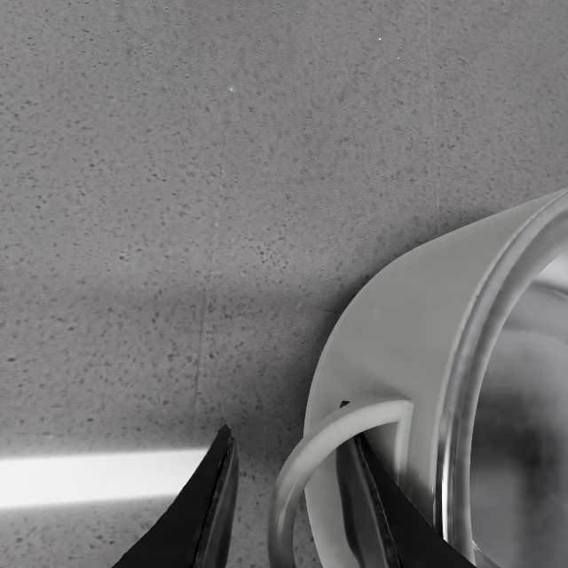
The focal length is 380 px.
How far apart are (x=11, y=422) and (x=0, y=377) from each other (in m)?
0.023

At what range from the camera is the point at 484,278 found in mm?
114

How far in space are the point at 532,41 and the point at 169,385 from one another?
41.0 cm

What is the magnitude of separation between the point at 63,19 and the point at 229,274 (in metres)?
0.193

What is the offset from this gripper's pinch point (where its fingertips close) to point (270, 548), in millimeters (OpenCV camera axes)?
(-5, 11, -35)

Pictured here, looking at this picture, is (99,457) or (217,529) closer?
(217,529)

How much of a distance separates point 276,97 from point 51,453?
0.825ft

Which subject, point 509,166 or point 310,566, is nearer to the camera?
point 310,566

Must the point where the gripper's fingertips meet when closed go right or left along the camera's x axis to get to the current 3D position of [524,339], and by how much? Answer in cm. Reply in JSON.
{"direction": "right", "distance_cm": 13.0}

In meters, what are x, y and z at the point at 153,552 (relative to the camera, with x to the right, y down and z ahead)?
(-0.026, 0.053, 0.076)

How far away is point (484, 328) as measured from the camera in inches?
4.52

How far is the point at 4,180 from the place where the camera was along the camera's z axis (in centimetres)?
21.1

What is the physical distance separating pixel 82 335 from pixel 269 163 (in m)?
0.152

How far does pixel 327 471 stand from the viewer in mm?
154

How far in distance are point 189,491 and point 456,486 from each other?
70mm

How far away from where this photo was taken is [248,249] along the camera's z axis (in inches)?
9.27

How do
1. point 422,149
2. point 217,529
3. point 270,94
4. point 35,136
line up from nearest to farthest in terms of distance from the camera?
point 217,529 < point 35,136 < point 270,94 < point 422,149

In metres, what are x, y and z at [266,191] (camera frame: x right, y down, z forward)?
(-0.011, -0.060, 0.247)

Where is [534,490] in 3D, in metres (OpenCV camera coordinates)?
(0.124, 0.102, 0.188)

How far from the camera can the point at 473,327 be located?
10.4cm

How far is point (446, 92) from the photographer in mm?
300

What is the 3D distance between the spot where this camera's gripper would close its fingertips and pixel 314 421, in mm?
48

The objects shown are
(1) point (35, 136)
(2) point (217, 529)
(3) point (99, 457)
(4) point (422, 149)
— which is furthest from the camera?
(4) point (422, 149)

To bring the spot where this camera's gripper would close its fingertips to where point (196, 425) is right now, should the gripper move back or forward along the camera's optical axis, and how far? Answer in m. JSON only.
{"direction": "forward", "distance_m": 0.078}

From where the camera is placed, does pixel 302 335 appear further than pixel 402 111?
No

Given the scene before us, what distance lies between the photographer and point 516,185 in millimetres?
297

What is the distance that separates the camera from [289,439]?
0.217m
